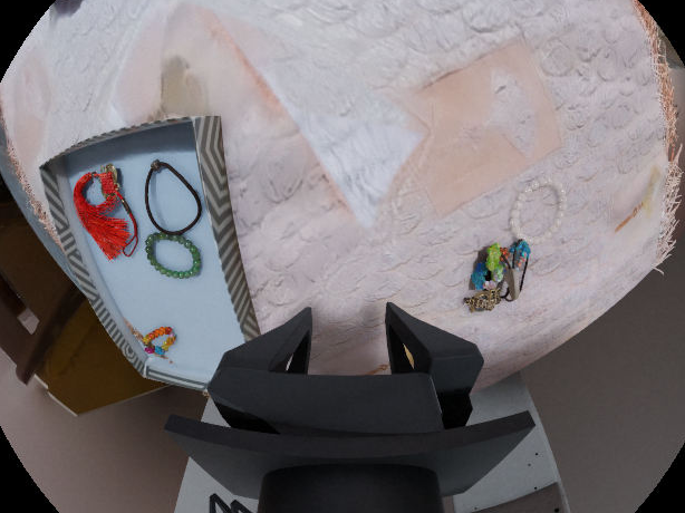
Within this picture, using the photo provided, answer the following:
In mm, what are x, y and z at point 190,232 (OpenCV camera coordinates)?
(-137, -21, 213)

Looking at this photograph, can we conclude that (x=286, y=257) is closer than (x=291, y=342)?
No

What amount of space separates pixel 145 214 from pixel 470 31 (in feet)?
1.016

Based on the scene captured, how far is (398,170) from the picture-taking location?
183mm

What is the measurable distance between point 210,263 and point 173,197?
7.1 cm

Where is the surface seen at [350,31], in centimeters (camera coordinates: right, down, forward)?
(0.5, -14.8, 13.1)

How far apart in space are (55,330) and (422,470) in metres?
0.807

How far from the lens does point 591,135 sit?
5.80 inches

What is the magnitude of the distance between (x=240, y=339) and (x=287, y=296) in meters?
0.097

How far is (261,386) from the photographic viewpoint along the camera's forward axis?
0.071 m

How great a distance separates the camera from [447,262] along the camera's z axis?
0.737ft

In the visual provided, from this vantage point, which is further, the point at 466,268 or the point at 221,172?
the point at 466,268

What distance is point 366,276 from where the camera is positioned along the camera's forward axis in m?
0.234

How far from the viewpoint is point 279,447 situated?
5.2 cm

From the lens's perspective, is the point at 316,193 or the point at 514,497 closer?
the point at 316,193

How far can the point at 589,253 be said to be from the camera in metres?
0.213

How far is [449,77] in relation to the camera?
14.4cm
